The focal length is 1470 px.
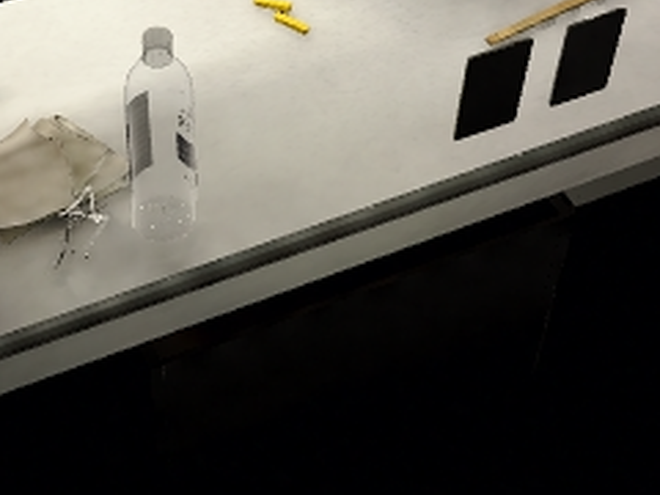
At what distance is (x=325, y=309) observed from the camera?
164.9 cm

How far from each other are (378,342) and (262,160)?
0.25m

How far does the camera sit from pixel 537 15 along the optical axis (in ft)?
6.25

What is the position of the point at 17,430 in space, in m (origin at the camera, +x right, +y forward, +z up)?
(-0.364, 1.701, -0.214)

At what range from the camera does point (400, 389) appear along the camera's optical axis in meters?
1.86

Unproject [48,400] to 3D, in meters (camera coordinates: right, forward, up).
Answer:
(-0.325, 1.684, -0.177)

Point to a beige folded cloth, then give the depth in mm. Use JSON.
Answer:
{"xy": [26, 180], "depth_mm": 1669}

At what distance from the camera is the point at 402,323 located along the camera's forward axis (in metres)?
1.75

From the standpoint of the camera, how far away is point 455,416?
1.99 m

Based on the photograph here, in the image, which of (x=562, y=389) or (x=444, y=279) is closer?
(x=444, y=279)

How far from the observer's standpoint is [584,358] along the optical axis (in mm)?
2080

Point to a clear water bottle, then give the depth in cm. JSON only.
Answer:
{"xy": [163, 207], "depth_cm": 159.3}

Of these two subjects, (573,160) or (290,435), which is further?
(290,435)

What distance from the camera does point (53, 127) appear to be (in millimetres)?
1728

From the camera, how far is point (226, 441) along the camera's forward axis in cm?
176.4

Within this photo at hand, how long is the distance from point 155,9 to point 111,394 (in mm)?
510

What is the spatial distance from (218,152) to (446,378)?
16.76 inches

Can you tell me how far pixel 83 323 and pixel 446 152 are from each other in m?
0.53

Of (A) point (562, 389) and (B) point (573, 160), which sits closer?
(B) point (573, 160)
